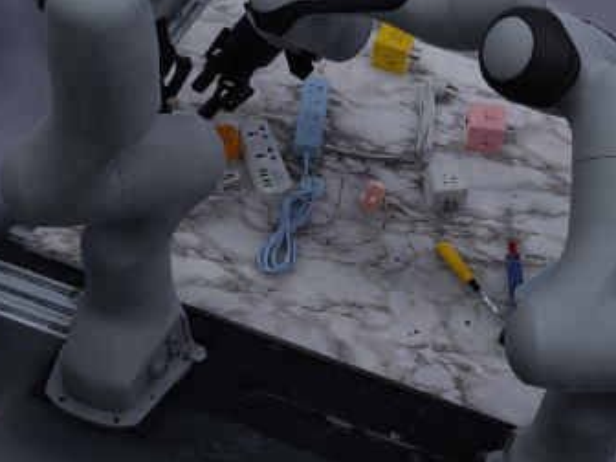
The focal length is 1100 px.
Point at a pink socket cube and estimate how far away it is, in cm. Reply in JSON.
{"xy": [477, 140], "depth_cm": 180.0}
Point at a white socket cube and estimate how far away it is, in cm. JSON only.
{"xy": [448, 198], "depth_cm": 171.0}
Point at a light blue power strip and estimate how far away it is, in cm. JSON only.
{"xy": [305, 140], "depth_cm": 174.7}
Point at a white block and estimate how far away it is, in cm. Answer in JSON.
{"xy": [274, 171], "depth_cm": 171.2}
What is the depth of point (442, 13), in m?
1.307
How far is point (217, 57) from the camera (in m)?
1.642
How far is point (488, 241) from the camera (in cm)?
171.8
